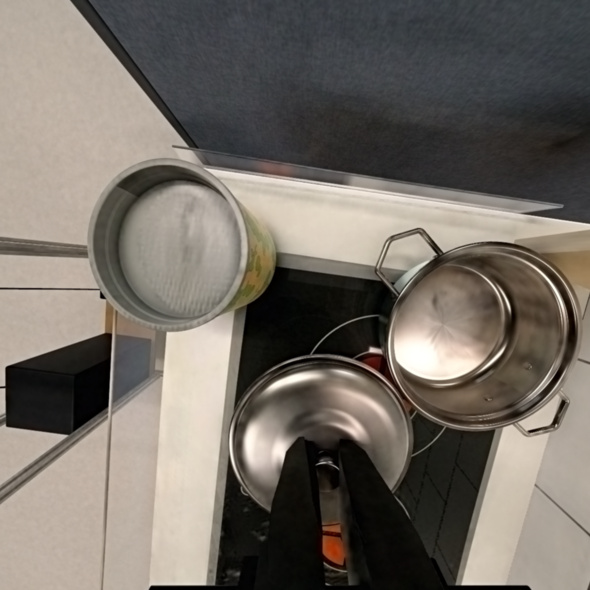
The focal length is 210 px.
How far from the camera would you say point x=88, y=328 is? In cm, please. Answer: Approx. 87.1 cm.
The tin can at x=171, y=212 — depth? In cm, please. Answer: Approx. 8.9 cm.
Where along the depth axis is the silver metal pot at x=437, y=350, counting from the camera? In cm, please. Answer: Approx. 13.8 cm.
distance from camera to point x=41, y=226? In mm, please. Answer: Approx. 818 mm.
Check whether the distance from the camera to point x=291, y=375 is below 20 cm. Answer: Yes.
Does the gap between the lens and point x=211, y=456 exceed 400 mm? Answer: No.
